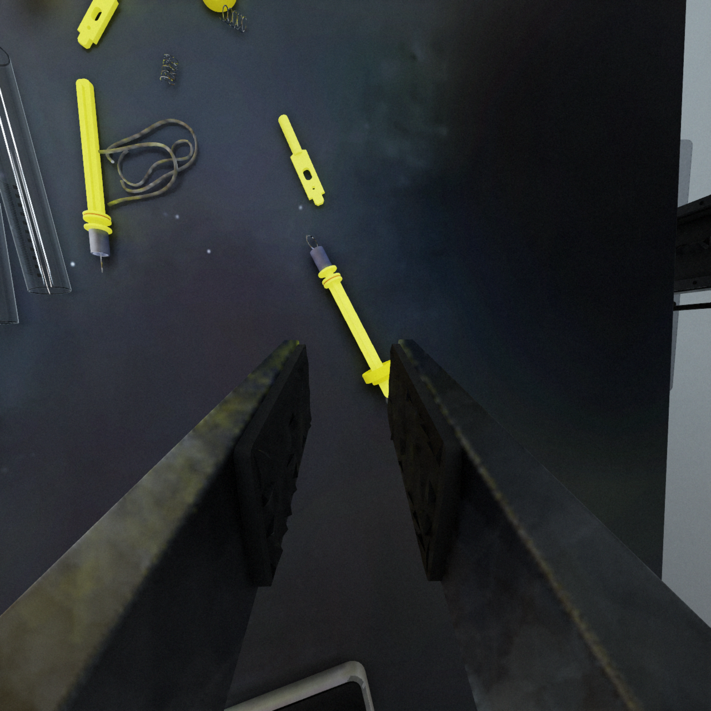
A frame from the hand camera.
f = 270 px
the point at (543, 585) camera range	1.9 centimetres
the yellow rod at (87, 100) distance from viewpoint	17.0 centimetres
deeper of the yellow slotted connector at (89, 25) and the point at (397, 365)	the yellow slotted connector at (89, 25)
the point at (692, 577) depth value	102.6 centimetres
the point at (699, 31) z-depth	88.1 centimetres
